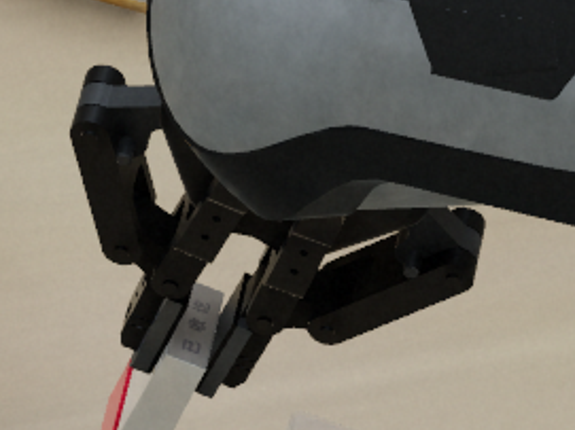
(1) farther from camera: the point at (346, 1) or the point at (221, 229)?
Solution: Probably the point at (221, 229).
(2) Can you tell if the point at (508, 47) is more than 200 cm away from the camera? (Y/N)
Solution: N
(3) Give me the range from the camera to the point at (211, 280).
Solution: Looks like 199 cm.
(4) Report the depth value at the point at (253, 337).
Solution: I'd say 170 cm.
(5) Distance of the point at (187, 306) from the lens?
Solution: Depth: 169 cm.
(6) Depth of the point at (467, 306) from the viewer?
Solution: 202 cm from the camera.
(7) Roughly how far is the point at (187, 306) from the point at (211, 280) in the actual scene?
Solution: Approximately 30 cm.
